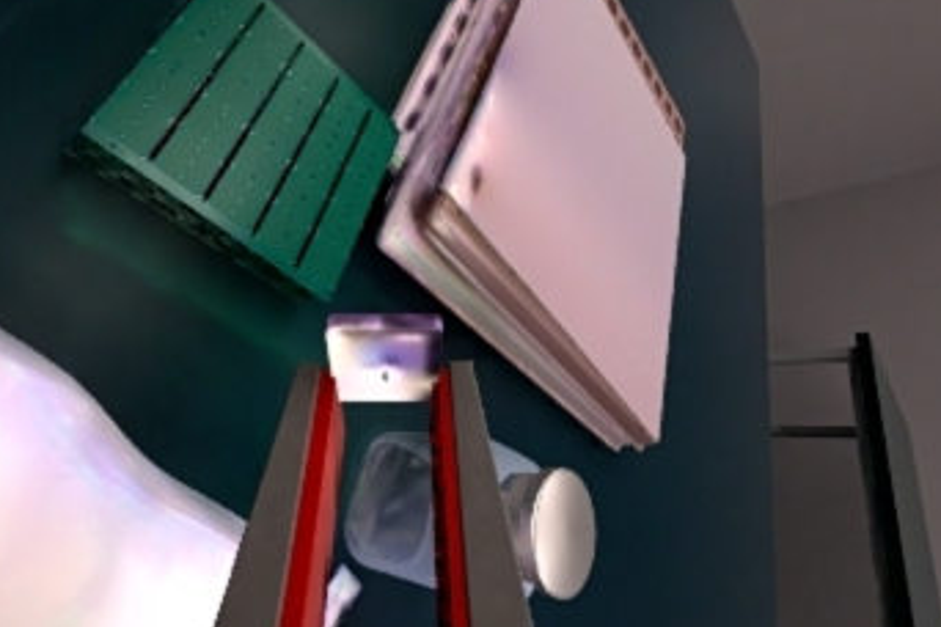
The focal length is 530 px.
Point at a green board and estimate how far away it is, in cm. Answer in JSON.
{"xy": [180, 166], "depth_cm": 21.0}
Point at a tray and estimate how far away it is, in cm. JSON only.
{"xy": [460, 240], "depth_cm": 31.2}
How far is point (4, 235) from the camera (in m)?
0.194
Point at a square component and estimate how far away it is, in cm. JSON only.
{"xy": [389, 358], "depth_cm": 9.8}
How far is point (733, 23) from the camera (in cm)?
125.1
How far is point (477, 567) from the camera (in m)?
0.074
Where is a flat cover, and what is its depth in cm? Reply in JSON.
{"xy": [579, 147], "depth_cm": 43.9}
